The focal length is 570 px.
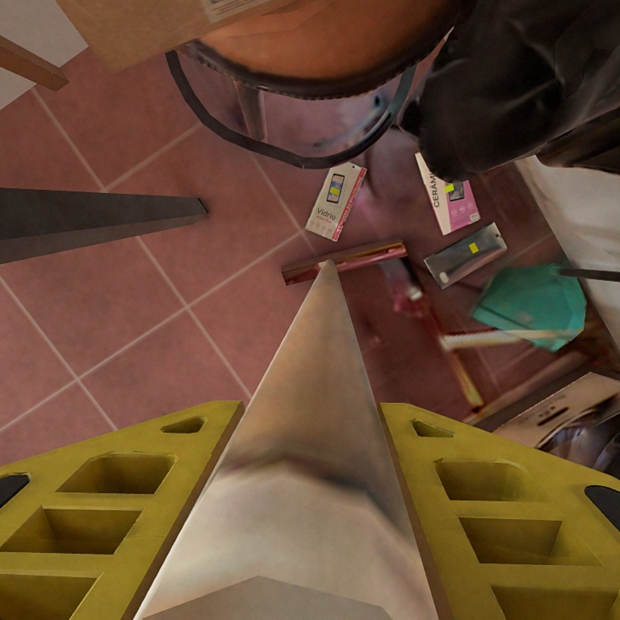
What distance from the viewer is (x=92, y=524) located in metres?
0.062

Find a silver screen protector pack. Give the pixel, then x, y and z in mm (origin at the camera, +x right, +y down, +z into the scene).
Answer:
[482,253], at (387, -126, 1289)

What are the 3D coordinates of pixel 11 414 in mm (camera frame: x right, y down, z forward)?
(-700, 245, 1344)

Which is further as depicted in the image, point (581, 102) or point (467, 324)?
point (467, 324)

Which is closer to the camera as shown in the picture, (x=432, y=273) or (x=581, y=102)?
(x=581, y=102)

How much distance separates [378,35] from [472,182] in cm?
82.9

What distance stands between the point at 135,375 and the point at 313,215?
21.82 inches

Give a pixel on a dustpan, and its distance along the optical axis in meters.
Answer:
[533, 312], 1.257 meters

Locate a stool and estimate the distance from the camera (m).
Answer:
[278,43], 0.491 m

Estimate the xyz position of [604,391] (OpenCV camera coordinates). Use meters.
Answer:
(0.568, 0.158, 1.106)

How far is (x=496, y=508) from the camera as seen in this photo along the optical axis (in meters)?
0.061

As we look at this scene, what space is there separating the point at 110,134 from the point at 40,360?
21.14 inches

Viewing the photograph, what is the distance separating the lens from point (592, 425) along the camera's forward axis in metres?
1.118

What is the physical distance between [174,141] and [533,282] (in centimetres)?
83.0

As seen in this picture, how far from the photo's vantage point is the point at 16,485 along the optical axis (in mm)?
65

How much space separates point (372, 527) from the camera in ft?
0.140

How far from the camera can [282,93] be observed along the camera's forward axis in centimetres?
53.8

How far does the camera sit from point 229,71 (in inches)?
20.74

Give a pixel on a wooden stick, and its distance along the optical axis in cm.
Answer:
(327,510), 4.3 cm

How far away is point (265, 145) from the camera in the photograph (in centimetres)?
101.0

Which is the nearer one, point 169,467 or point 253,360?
point 169,467
